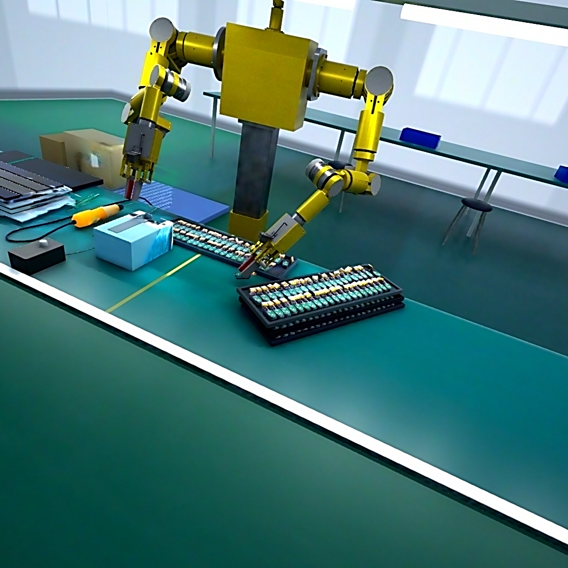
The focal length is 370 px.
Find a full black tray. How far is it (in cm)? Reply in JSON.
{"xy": [391, 300], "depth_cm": 108.8}
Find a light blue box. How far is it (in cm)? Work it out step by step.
Pixel: (145, 240)
Opposite edges: (96, 256), (172, 225)
Span in pixels = √((172 - 96)² + (256 - 225)²) = 82 px
Physical span ≈ 23.3 cm
Distance from the camera = focal length · physical span / span in pixels = 370 · 23.3 / 82 = 105.1 cm
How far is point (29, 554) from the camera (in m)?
0.46
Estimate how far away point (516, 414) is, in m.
0.83
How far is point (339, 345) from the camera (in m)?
0.92
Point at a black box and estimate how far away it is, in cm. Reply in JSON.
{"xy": [49, 257], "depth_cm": 96.7}
